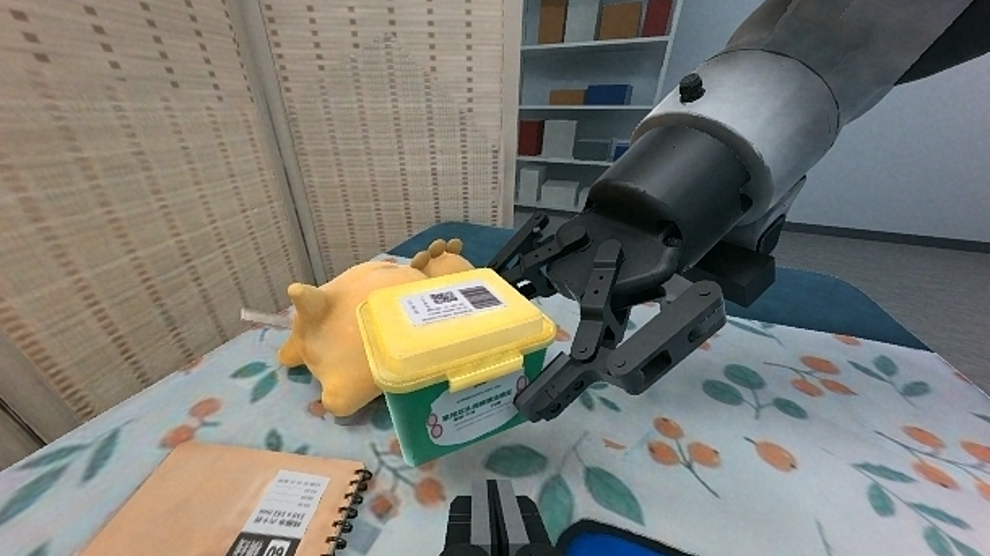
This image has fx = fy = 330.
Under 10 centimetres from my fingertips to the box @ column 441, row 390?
Yes
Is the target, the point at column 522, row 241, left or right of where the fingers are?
Right
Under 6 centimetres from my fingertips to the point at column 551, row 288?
No
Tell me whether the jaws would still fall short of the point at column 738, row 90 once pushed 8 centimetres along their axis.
No
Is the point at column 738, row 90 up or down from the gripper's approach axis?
Up
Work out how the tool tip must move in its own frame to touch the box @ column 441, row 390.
2.0 centimetres left, 3.6 centimetres up and 2.9 centimetres forward
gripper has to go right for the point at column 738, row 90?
Yes
